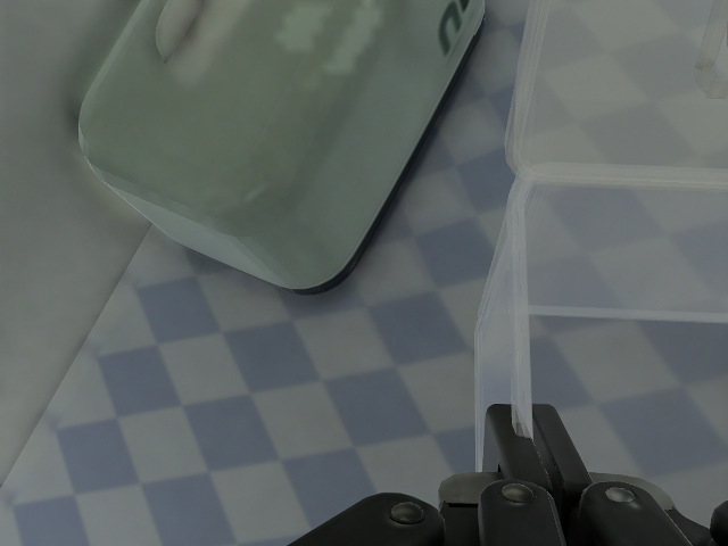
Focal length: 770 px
1. distance from camera to pixel (x=398, y=531) in cm? Digits only.
11.0
2. whether pixel (x=266, y=116) is farther from the viewer than pixel (x=515, y=539)
yes
3. What's the camera depth reading for pixel (x=333, y=243) in cm? Digits only.
31.5
4. how far between pixel (x=398, y=531) and pixel (x=333, y=243)
[cm] Digits only.
21.2
5. Quick one: depth of pixel (x=402, y=23) in cm? Digits only.
29.3
6. Could you work out the distance between pixel (x=266, y=116) and pixel (x=515, y=539) in cm? Digits only.
18.7
7. what depth is pixel (x=408, y=8) at
[cm] Digits only.
29.4
